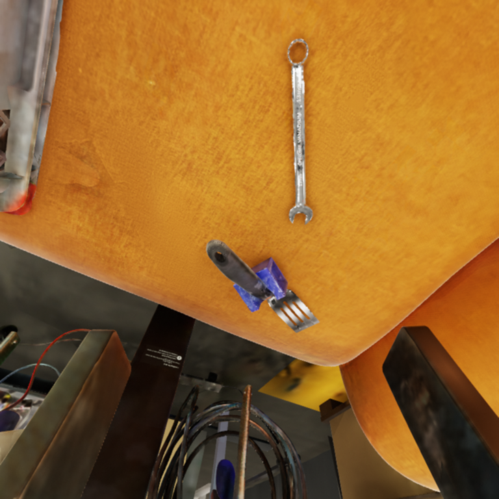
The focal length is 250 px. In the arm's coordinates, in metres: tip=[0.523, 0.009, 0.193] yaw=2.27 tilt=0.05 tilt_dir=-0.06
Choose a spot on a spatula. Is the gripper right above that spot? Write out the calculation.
Spatula: pixel (249, 290)
Where the gripper would land: (259, 163)
Offset right in the picture ≈ -0.009 m
Offset up in the picture ≈ -0.127 m
Picture right, in the arm's axes = (cos(yaw), sin(yaw)) = (cos(2.27), sin(2.27)) = (-0.644, 0.765)
Picture up, in the arm's axes = (-sin(yaw), cos(yaw)) = (-0.765, -0.644)
Move = offset right × picture right + offset up × picture up = -0.009 × (-0.644, 0.765) + (-0.127) × (-0.765, -0.644) = (0.103, 0.075) m
New position = tip + move = (0.523, 0.009) + (0.103, 0.075) = (0.626, 0.084) m
Distance to move = √(0.103² + 0.075²) = 0.127 m
Lined up (within 0.02 m)? 0.127 ≥ 0.02, so no
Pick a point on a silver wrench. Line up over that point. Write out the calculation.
Silver wrench: pixel (296, 98)
Where the gripper would land: (259, 163)
Offset right in the picture ≈ 0.032 m
Offset up in the picture ≈ 0.060 m
Picture right, in the arm's axes = (cos(yaw), sin(yaw)) = (cos(2.27), sin(2.27)) = (-0.644, 0.765)
Picture up, in the arm's axes = (-sin(yaw), cos(yaw)) = (-0.765, -0.644)
Move = offset right × picture right + offset up × picture up = 0.032 × (-0.644, 0.765) + 0.060 × (-0.765, -0.644) = (-0.067, -0.014) m
New position = tip + move = (0.523, 0.009) + (-0.067, -0.014) = (0.456, -0.005) m
Distance to move = √((-0.067)² + (-0.014)²) = 0.068 m
Lined up to begin with (within 0.02 m)? 0.068 ≥ 0.02, so no
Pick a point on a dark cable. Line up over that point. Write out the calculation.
Dark cable: pixel (189, 416)
Where the gripper would land: (259, 163)
Offset right in the picture ≈ -0.081 m
Offset up in the picture ≈ -0.278 m
Picture right, in the arm's axes = (cos(yaw), sin(yaw)) = (cos(2.27), sin(2.27)) = (-0.644, 0.765)
Picture up, in the arm's axes = (-sin(yaw), cos(yaw)) = (-0.765, -0.644)
Move = offset right × picture right + offset up × picture up = -0.081 × (-0.644, 0.765) + (-0.278) × (-0.765, -0.644) = (0.265, 0.117) m
New position = tip + move = (0.523, 0.009) + (0.265, 0.117) = (0.788, 0.126) m
Distance to move = √(0.265² + 0.117²) = 0.290 m
Lined up to begin with (within 0.02 m)? 0.290 ≥ 0.02, so no
